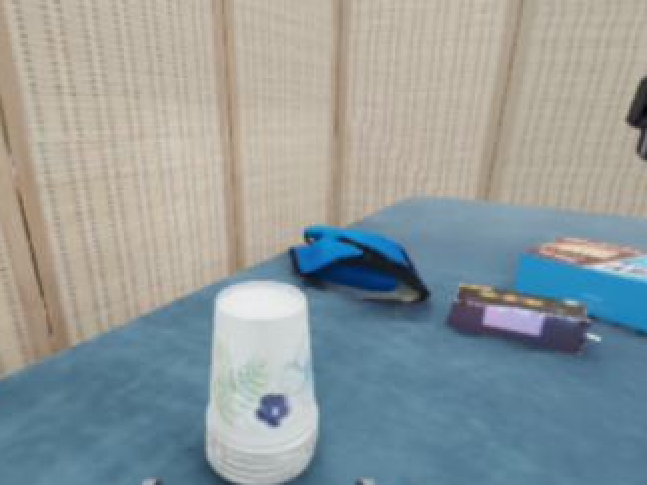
quick q: the surface at column 594, row 70 under 990 millimetres from the cam? (yes/no) Answer: no
depth from camera for the small black box at column 546, row 324 Answer: 397 millimetres
If I'm looking through this camera, how far away is the blue cloth at column 378, row 280? Answer: 478 millimetres
Any idea how far the blue cloth at column 378, row 280 is from the small black box at column 546, row 324? Answer: 165 millimetres
Tell me the distance from the viewpoint to the surface at column 202, row 144. Answer: 877 millimetres
am i right that the surface at column 414, row 128 is further from camera than the surface at column 238, row 90
(yes/no) Answer: yes
